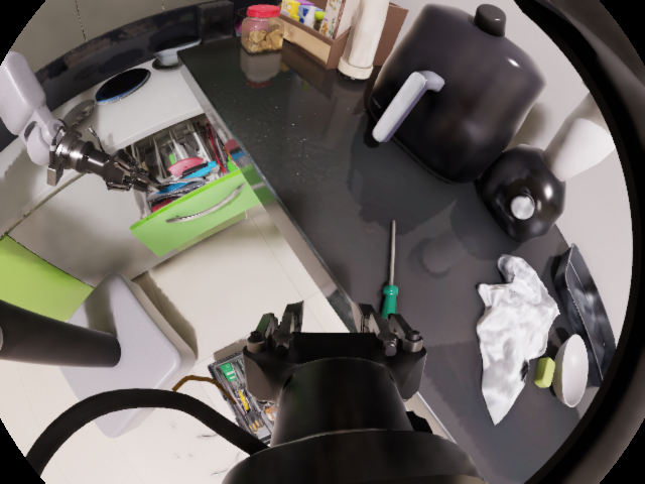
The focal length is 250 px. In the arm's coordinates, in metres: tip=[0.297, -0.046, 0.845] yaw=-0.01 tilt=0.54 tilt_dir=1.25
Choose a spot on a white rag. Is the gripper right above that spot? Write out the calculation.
White rag: pixel (504, 363)
Where the gripper would land: (283, 341)
Gap right in the picture ≈ 0.272 m
Gap up in the picture ≈ -0.090 m
Picture right, in the arm's axes = (cos(yaw), sin(yaw)) = (cos(-0.01), sin(-0.01)) = (1.000, -0.010)
Picture up, in the arm's axes = (-sin(yaw), cos(yaw)) = (0.010, 1.000)
Move = gap right × picture right + gap up × picture up = 0.272 × (1.000, -0.010) + (-0.090) × (0.010, 1.000) = (0.271, -0.093) m
Goal = tip + move = (0.297, -0.046) + (0.271, -0.093) = (0.568, -0.139) m
Distance to move = √(0.271² + (-0.093)²) = 0.287 m
Lined up (within 0.02 m)? 0.287 ≥ 0.02, so no
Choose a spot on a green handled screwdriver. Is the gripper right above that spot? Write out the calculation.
Green handled screwdriver: pixel (386, 309)
Where the gripper would land: (283, 341)
Gap right in the picture ≈ 0.076 m
Gap up in the picture ≈ 0.002 m
Picture right, in the arm's axes = (cos(yaw), sin(yaw)) = (cos(-0.01), sin(-0.01)) = (1.000, -0.010)
Picture up, in the arm's axes = (-sin(yaw), cos(yaw)) = (0.010, 1.000)
Move = gap right × picture right + gap up × picture up = 0.076 × (1.000, -0.010) + 0.002 × (0.010, 1.000) = (0.076, 0.001) m
Goal = tip + move = (0.297, -0.046) + (0.076, 0.001) = (0.373, -0.045) m
Distance to move = √(0.076² + 0.001²) = 0.076 m
Lined up (within 0.02 m)? 0.076 ≥ 0.02, so no
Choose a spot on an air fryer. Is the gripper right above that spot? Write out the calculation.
Air fryer: pixel (440, 114)
Where the gripper would land: (283, 341)
Gap right in the picture ≈ 0.163 m
Gap up in the picture ≈ 0.261 m
Picture right, in the arm's axes = (cos(yaw), sin(yaw)) = (cos(-0.01), sin(-0.01)) = (1.000, -0.010)
Picture up, in the arm's axes = (-sin(yaw), cos(yaw)) = (0.010, 1.000)
Move = gap right × picture right + gap up × picture up = 0.163 × (1.000, -0.010) + 0.261 × (0.010, 1.000) = (0.166, 0.259) m
Goal = tip + move = (0.297, -0.046) + (0.166, 0.259) = (0.463, 0.213) m
Distance to move = √(0.166² + 0.259²) = 0.308 m
Lined up (within 0.02 m)? 0.308 ≥ 0.02, so no
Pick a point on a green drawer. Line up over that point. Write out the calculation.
Green drawer: pixel (161, 223)
Where the gripper would land: (283, 341)
Gap right in the picture ≈ -0.314 m
Gap up in the picture ≈ 0.193 m
Picture right, in the arm's axes = (cos(yaw), sin(yaw)) = (cos(-0.01), sin(-0.01)) = (1.000, -0.010)
Picture up, in the arm's axes = (-sin(yaw), cos(yaw)) = (0.010, 1.000)
Move = gap right × picture right + gap up × picture up = -0.314 × (1.000, -0.010) + 0.193 × (0.010, 1.000) = (-0.312, 0.196) m
Goal = tip + move = (0.297, -0.046) + (-0.312, 0.196) = (-0.015, 0.150) m
Distance to move = √((-0.312)² + 0.196²) = 0.368 m
Lined up to begin with (within 0.02 m)? 0.368 ≥ 0.02, so no
